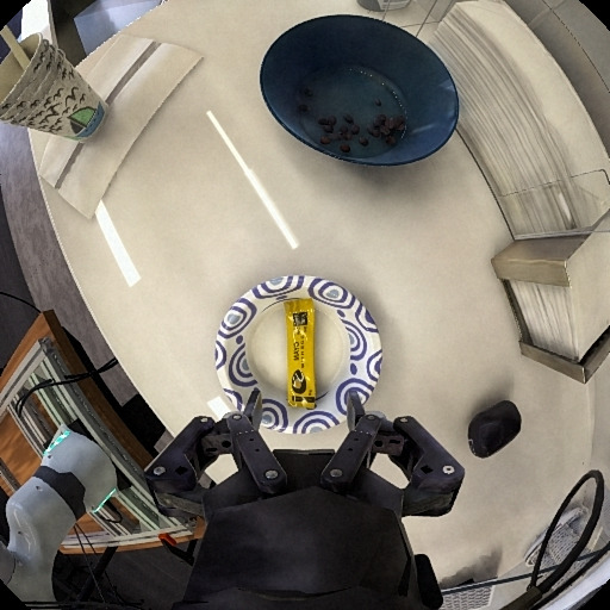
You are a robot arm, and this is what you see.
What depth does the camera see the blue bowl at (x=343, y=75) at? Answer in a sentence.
Along the camera's viewing axis, the blue bowl at (x=343, y=75) is 23.3 cm out.

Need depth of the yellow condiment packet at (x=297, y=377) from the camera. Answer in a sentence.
In camera coordinates, the yellow condiment packet at (x=297, y=377) has a depth of 26.1 cm.

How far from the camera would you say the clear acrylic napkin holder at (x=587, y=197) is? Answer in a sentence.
The clear acrylic napkin holder at (x=587, y=197) sits 13.6 cm from the camera.

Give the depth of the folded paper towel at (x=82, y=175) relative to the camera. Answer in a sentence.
Seen from the camera, the folded paper towel at (x=82, y=175) lies at a depth of 23.7 cm.

